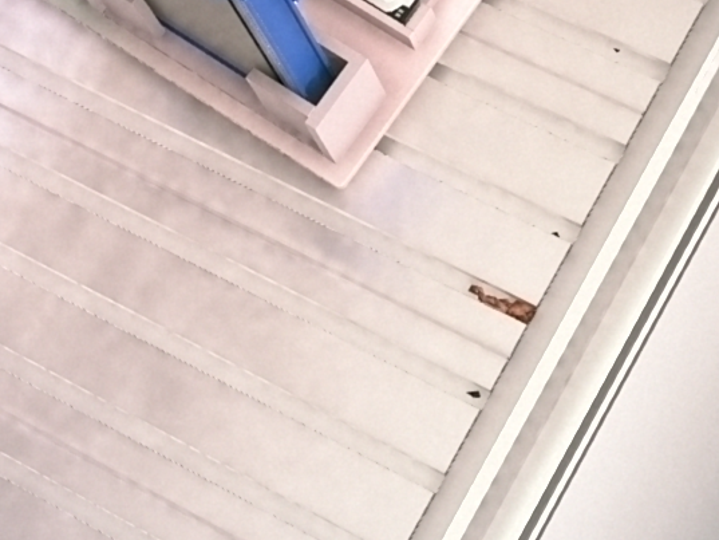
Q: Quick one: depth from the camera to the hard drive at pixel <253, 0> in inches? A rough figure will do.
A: 41 in
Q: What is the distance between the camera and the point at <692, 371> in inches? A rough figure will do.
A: 53 in
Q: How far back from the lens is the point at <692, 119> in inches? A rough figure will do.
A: 45 in
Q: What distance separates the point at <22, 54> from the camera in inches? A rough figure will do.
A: 47 in
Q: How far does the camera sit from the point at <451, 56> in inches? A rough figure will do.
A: 46 in
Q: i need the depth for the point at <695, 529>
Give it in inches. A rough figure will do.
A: 62 in
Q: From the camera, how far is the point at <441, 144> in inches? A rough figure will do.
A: 45 in
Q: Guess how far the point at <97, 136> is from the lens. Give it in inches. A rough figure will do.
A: 47 in
